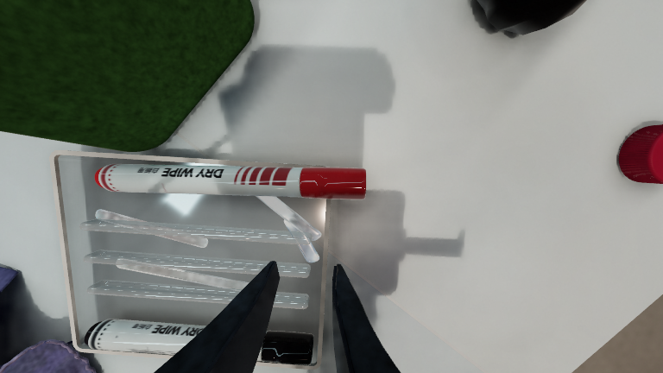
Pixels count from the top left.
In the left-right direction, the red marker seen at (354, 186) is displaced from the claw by 2.3 cm to the right.
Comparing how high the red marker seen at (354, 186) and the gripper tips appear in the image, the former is higher.
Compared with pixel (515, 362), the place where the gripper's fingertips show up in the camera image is higher.
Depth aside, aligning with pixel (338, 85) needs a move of 1.6 cm to the right and 8.6 cm up.
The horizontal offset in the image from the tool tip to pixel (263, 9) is 2.5 cm to the left.
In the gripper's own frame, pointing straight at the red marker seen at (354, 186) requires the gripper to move up.
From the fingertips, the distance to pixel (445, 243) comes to 8.6 cm.
